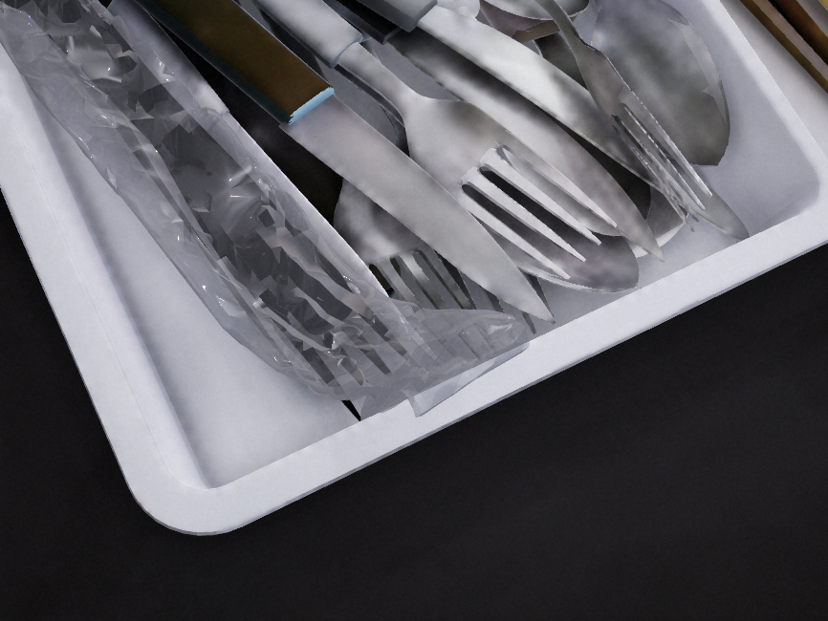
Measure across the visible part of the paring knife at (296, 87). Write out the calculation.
Actual size ≈ 1.7 cm
Edges: (272, 116), (312, 69)
Size in the image = sqrt((312 - 272)^2 + (116 - 69)^2) = 62 px
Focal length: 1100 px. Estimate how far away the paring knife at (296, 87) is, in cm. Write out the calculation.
Depth = focal length * actual size / size in the image = 1100 * 1.7 / 62 = 30.2 cm
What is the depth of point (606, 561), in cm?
29.6
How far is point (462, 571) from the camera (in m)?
0.290
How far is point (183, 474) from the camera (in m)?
0.260
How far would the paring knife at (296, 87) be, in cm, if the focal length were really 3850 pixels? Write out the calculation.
Depth = focal length * actual size / size in the image = 3850 * 1.7 / 62 = 105.6 cm
